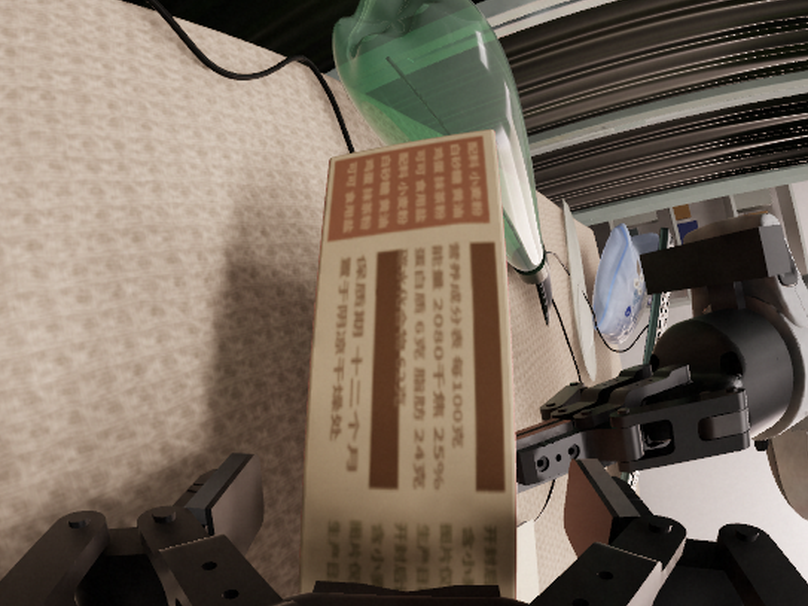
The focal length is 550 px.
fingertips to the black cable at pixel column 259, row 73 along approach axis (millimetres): 88
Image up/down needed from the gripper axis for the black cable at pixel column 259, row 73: up
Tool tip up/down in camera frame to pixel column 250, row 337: up
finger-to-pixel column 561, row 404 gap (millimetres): 132
